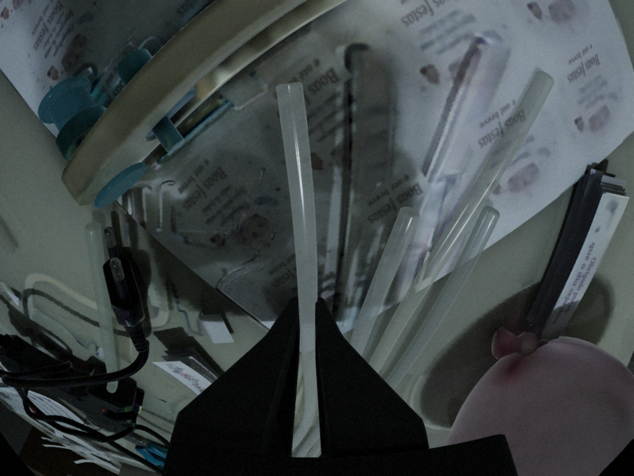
Of the two, the spot at pixel (x=480, y=95) and the cream circle cutter @ (x=173, y=92), the one nearest the camera is the cream circle cutter @ (x=173, y=92).
Of the two, the clear glue stick @ (x=288, y=96) and the spot at pixel (x=148, y=271), the one nearest the camera is the clear glue stick @ (x=288, y=96).
Of the two, the spot at pixel (x=332, y=114) and the spot at pixel (x=568, y=240), the one nearest the camera is the spot at pixel (x=332, y=114).
Of the two, the printed paper strip @ (x=603, y=224) and the spot at pixel (x=21, y=327), the one nearest the camera is the printed paper strip @ (x=603, y=224).
Of the two, the spot at pixel (x=373, y=95) and the spot at pixel (x=473, y=269), the one nearest the camera is the spot at pixel (x=373, y=95).
